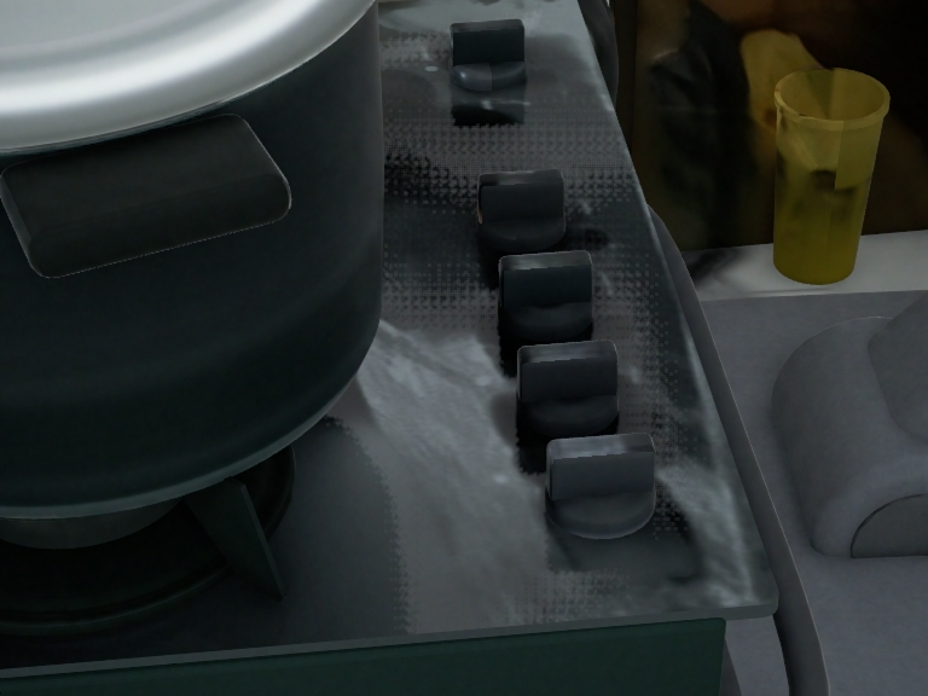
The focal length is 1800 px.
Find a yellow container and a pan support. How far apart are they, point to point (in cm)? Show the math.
Yellow container: pixel (807, 152), depth ≈ 199.4 cm
Pan support: pixel (235, 533), depth ≈ 58.0 cm
Offset across the image ≈ 53.3 cm
Depth offset = 199.4 − 58.0 = 141.4 cm
Total distance = √(offset across the image² + depth offset²) = √(53.3² + 141.4²) = 151.1 cm
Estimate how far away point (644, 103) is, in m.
2.056
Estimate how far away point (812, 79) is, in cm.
205.7
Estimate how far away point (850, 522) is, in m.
1.335
